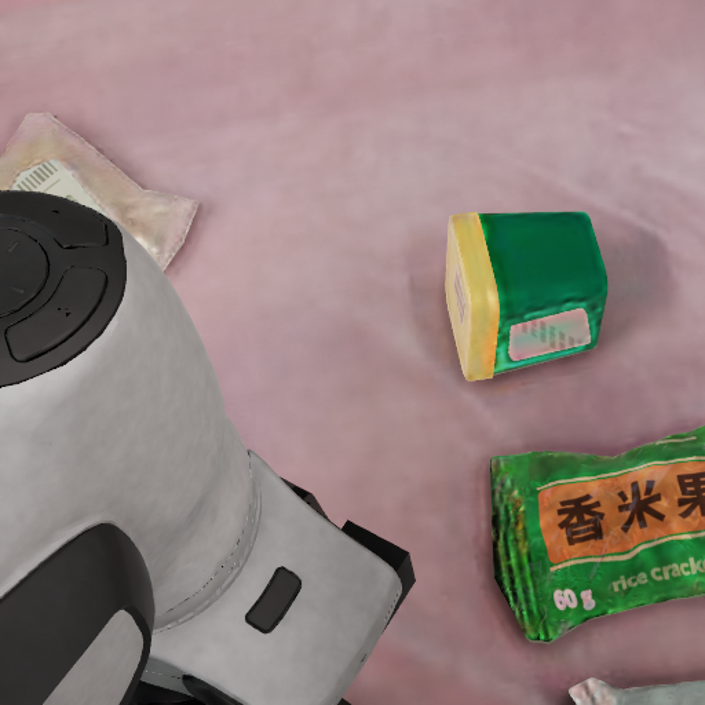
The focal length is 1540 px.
* **the green box seen at column 536, row 307 depth:** 0.825 m.
* **larger camera distance the point at column 142, row 650 or the point at column 518, row 617:** The point at column 518, row 617.
* **depth reading for the point at column 216, row 541:** 0.469 m.
* **sensor-to-point at column 262, row 635 distance:** 0.481 m.
* **distance from camera to the point at column 110, row 397:** 0.384 m.
* **the point at column 79, row 230 distance to camera:** 0.394 m.
* **the point at column 226, row 434 z-depth:** 0.480 m.
